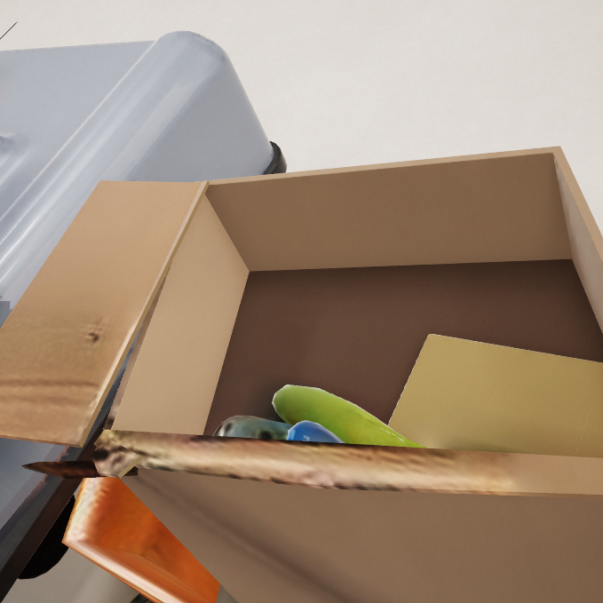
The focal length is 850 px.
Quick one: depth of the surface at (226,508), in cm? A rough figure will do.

59 cm

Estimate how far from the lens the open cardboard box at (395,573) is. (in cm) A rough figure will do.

59 cm

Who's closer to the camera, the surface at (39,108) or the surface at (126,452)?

the surface at (126,452)

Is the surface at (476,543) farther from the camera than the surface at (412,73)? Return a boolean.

false

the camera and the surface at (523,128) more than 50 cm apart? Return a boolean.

true

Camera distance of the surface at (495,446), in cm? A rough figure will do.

58 cm

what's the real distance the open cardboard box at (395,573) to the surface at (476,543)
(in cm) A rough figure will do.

9 cm

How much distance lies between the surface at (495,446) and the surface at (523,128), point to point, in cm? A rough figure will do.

79 cm

